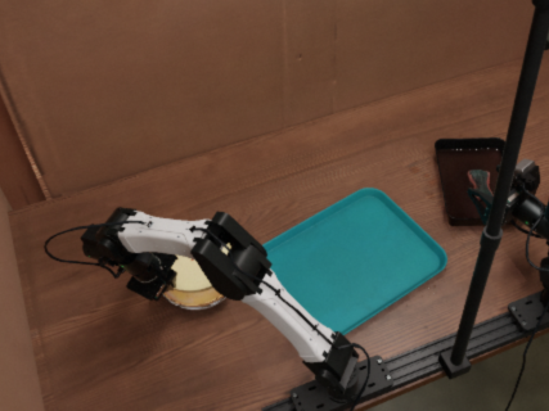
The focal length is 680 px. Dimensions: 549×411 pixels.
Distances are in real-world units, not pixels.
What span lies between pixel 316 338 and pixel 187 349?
36.5 cm

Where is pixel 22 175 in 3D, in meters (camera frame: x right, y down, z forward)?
(-0.635, -0.076, 1.728)

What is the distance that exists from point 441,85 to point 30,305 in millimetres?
1249

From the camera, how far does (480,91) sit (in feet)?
6.302

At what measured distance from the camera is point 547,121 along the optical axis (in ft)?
6.004

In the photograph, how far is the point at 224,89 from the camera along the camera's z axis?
1.692 m

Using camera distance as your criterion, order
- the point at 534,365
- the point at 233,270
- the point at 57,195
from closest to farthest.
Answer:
1. the point at 233,270
2. the point at 57,195
3. the point at 534,365

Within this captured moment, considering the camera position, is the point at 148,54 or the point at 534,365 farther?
the point at 534,365

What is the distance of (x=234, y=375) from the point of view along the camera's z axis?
4.621 ft

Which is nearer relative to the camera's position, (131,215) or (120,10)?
(131,215)

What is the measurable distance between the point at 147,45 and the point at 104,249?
1.728ft

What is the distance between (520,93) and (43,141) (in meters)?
1.147

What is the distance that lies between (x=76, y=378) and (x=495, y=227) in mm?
914

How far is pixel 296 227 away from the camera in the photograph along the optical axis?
162.3cm

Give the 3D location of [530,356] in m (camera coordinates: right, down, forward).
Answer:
(0.833, 0.492, 2.181)

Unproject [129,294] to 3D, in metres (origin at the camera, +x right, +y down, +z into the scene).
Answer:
(-0.330, 0.203, 1.551)

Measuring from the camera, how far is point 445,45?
1856 millimetres

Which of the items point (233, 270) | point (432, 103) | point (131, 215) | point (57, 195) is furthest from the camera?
point (432, 103)

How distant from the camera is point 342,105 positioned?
6.184 ft

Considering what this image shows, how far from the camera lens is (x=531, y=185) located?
1288mm

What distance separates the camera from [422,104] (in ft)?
6.233

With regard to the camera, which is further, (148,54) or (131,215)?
(148,54)

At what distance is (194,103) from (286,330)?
717mm
